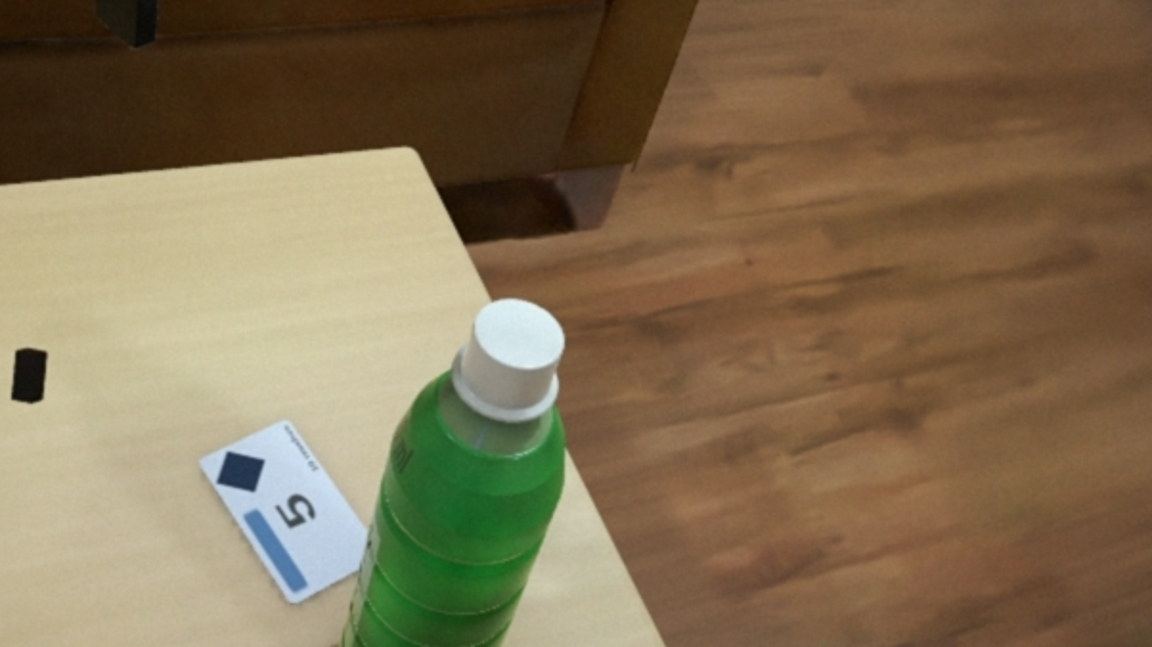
camera depth of the white card	60.9 cm
true width of the white card	4.9 cm
